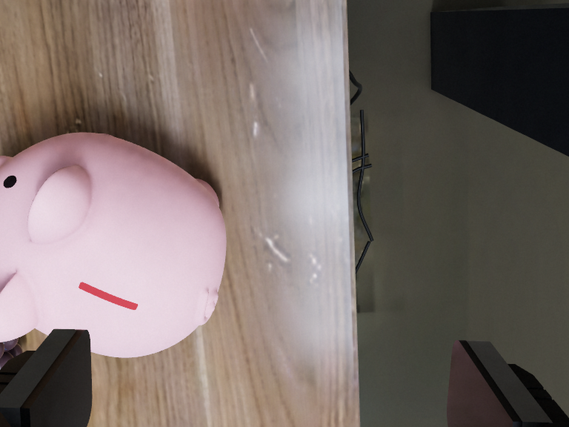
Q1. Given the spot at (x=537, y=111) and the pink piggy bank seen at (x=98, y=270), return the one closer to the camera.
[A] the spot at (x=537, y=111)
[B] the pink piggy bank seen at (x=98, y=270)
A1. [B]

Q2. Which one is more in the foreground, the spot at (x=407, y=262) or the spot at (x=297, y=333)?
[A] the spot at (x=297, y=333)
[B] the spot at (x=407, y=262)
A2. [A]

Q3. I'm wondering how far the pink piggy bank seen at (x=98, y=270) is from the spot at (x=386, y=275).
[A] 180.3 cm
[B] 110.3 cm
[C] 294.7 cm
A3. [B]

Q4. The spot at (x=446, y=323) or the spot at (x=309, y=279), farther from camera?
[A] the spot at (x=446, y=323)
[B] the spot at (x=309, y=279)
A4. [A]

